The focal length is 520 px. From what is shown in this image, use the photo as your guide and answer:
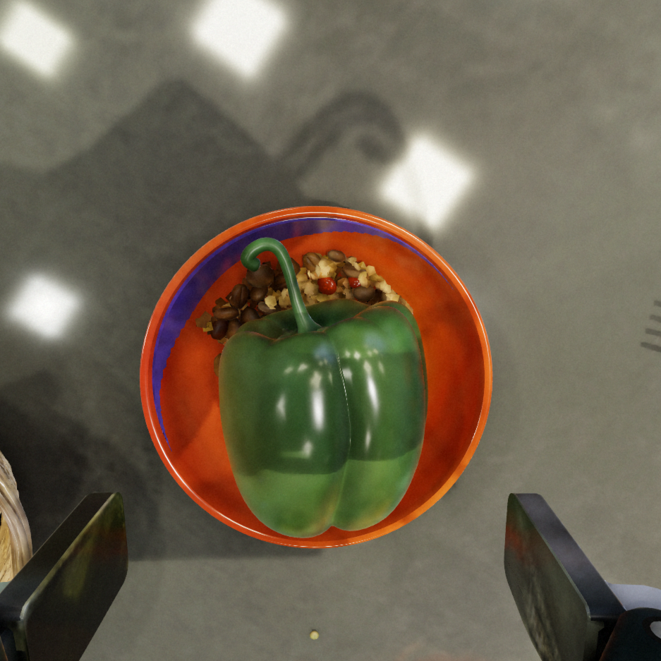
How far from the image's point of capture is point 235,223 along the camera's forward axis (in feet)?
0.792

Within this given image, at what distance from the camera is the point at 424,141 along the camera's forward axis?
0.238 meters

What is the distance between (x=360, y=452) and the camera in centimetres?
16.7

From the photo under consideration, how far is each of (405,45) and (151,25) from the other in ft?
0.363

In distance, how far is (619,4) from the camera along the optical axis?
0.758 feet

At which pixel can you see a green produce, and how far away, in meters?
(346, 362), 0.164 meters

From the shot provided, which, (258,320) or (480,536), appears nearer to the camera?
(258,320)

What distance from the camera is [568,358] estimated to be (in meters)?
0.255

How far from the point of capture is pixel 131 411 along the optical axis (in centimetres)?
25.4

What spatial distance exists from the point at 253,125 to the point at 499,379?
166mm

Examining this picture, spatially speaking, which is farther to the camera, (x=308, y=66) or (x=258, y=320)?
(x=308, y=66)

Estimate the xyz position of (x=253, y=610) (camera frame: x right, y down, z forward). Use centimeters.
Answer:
(-4.0, 14.7, 27.2)

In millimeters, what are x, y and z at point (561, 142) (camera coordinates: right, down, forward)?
(106, -86, 239)

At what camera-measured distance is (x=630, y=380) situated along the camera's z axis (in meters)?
0.257

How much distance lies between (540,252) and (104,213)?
0.667ft

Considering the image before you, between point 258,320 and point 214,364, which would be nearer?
point 258,320

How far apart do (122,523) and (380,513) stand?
96mm

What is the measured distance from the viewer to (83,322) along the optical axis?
9.72 inches

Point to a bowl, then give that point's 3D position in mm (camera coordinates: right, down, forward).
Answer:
(163,344), at (-67, 6, 209)
